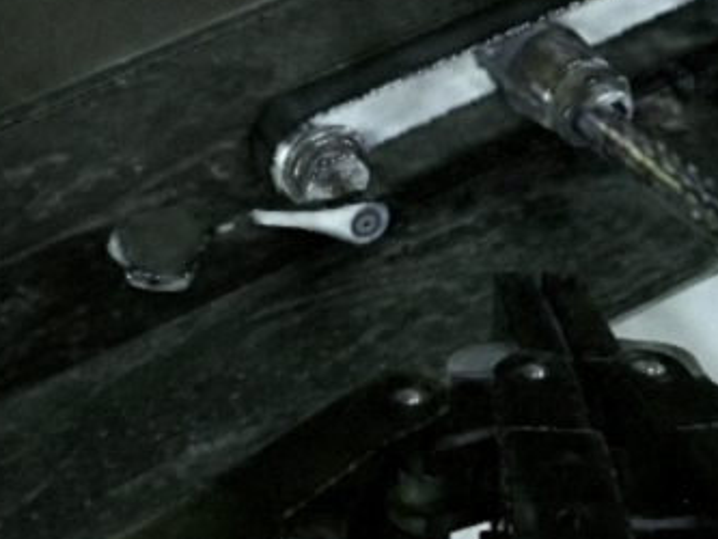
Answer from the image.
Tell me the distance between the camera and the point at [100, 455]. 348 millimeters
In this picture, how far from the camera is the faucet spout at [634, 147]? 309 millimeters
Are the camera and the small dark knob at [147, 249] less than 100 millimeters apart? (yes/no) no
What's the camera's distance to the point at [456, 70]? 349 millimeters
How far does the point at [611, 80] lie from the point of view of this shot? 332 millimeters
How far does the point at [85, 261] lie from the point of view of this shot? 357 millimeters
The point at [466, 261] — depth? 379 millimeters
